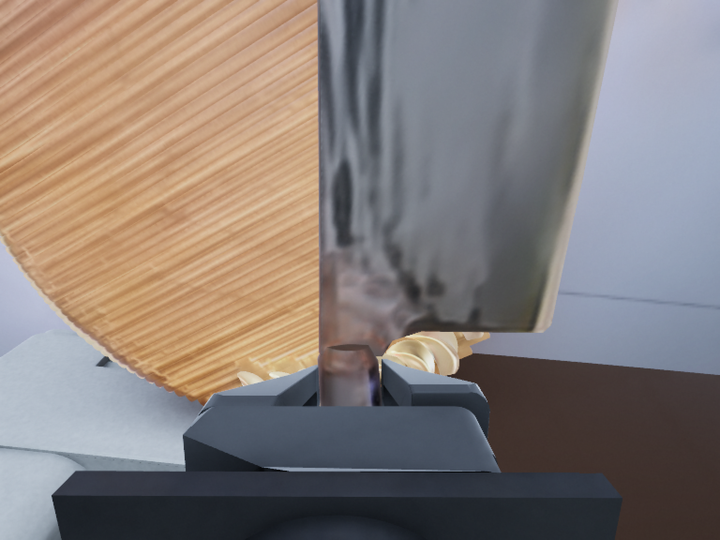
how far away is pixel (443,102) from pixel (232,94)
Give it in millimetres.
Somewhere around 191 millimeters.
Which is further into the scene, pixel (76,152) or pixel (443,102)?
Pixel (76,152) sits farther back.
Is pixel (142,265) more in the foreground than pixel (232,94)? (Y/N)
N.
